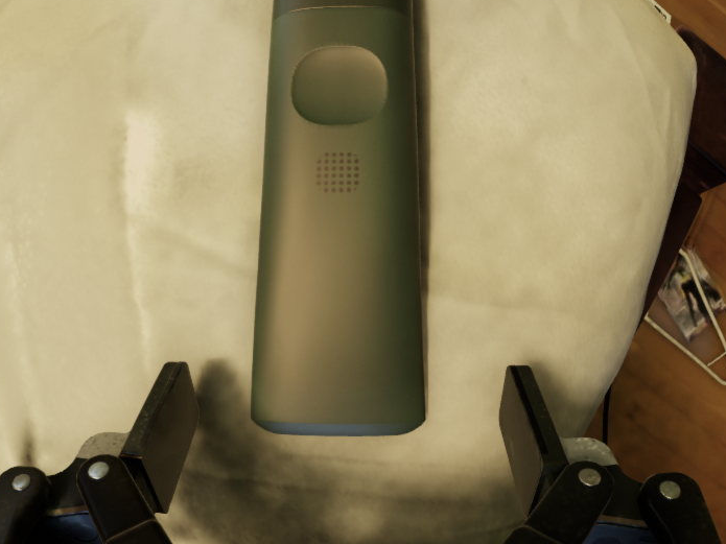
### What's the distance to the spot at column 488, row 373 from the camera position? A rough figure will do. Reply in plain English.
Its depth is about 15 cm.

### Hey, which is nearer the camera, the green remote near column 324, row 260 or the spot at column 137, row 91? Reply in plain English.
Should be the green remote near column 324, row 260.

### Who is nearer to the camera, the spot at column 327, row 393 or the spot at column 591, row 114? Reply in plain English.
The closer one is the spot at column 327, row 393.

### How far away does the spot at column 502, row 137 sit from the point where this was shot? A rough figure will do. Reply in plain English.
17 cm, roughly.

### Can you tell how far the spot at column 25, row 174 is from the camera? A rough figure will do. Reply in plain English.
About 16 cm from the camera.

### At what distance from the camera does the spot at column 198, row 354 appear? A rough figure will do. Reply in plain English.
Close to 15 cm.

